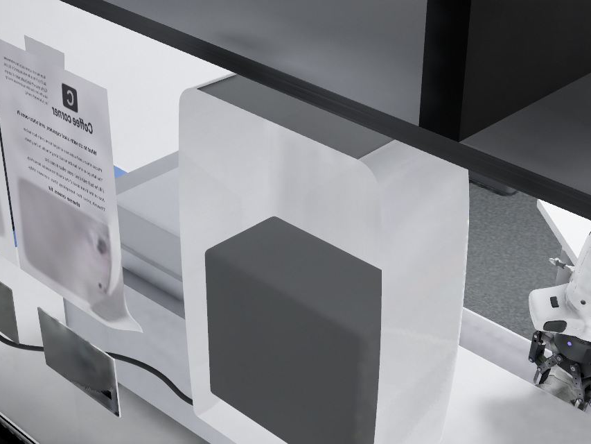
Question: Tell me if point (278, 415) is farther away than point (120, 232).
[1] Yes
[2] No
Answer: 2

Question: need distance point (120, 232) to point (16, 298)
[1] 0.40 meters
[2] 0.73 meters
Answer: 1

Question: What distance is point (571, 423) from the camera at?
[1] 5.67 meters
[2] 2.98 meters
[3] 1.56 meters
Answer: 3

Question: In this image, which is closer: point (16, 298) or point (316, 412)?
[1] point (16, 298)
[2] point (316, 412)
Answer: 2

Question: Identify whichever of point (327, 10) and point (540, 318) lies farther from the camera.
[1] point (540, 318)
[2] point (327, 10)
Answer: 1

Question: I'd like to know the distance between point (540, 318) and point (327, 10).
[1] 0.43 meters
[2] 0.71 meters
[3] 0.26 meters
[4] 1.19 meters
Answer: 2

